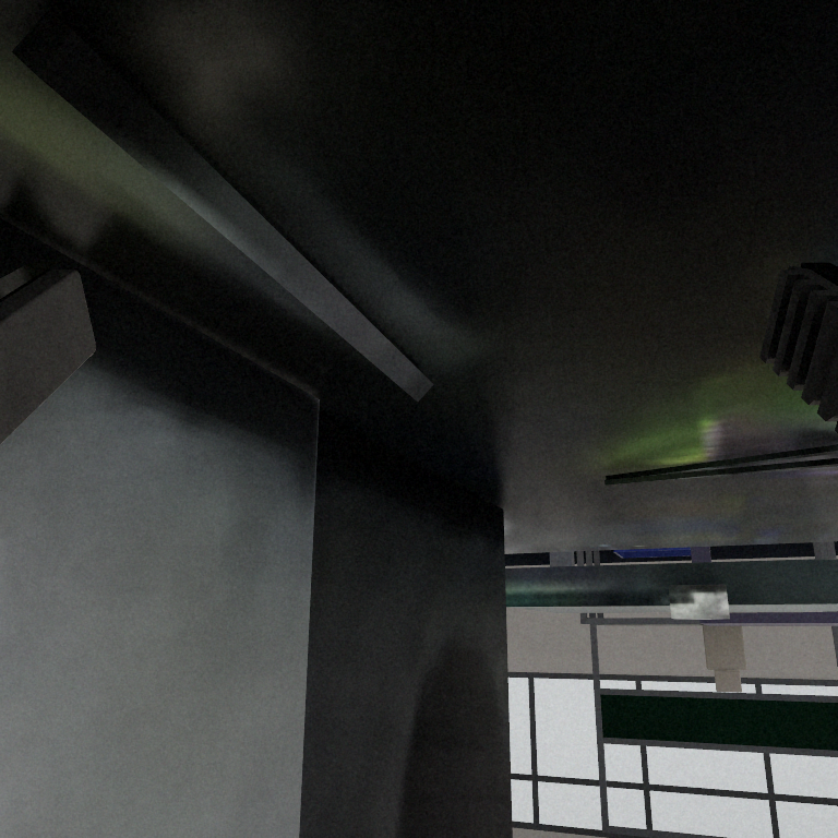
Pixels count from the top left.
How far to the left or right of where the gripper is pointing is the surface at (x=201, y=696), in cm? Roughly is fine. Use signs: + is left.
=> 4
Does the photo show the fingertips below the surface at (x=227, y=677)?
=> no
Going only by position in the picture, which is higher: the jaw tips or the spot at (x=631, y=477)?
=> the jaw tips
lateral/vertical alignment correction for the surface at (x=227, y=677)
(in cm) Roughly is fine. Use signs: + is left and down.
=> [4, 8]
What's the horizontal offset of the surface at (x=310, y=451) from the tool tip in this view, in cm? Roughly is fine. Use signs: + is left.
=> 3
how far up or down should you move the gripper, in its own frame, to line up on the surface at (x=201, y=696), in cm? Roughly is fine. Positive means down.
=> 8
